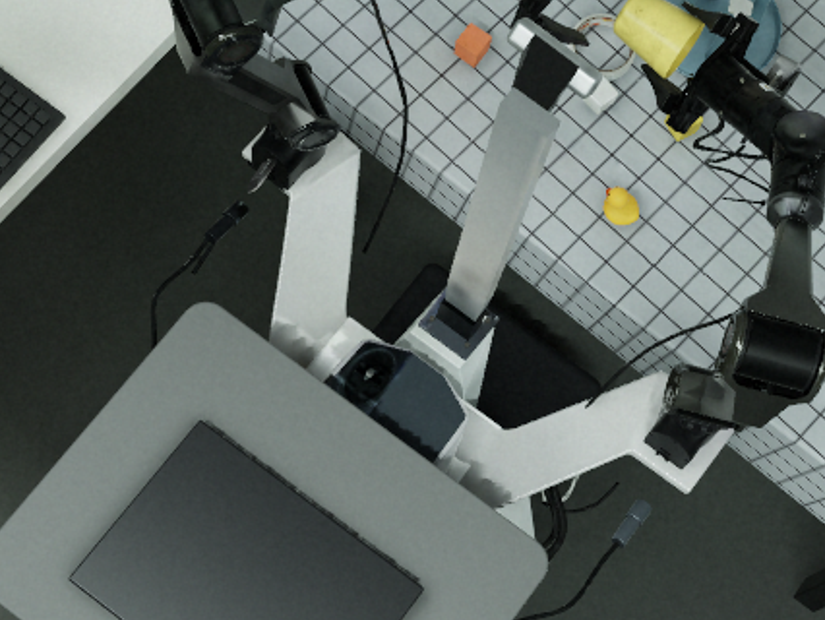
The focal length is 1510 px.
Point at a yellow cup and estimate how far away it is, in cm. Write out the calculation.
Location: (643, 14)
Edges: (638, 55), (672, 3)
Span in pixels = √((672 − 638)² + (55 − 3)²) = 62 px
Real span ≈ 6.7 cm
Distance = focal length × real span / span in pixels = 1510 × 6.7 / 62 = 163.2 cm
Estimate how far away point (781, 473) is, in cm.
201.7
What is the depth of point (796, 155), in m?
1.540
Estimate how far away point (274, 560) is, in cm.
168.6
